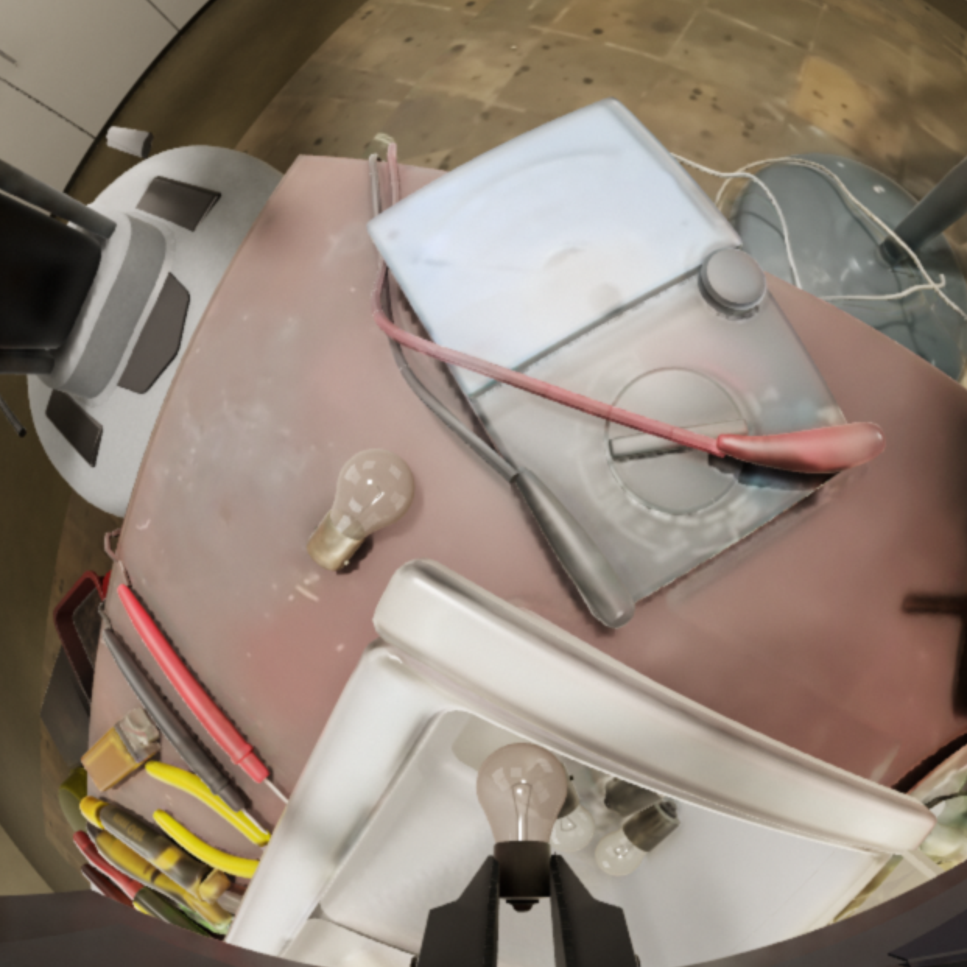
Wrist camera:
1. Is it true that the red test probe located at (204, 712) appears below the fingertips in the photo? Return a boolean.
False.
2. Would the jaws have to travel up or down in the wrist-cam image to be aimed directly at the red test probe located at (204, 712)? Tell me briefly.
Up from the camera's view.
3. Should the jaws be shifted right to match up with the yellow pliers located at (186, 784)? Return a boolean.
False
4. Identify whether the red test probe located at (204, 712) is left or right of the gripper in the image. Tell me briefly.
Left, that's it.
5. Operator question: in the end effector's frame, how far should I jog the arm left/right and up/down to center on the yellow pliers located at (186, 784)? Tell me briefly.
You'd move 6.2 inches left and 1.2 inches down.
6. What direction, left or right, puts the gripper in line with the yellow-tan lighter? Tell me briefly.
The answer is left.
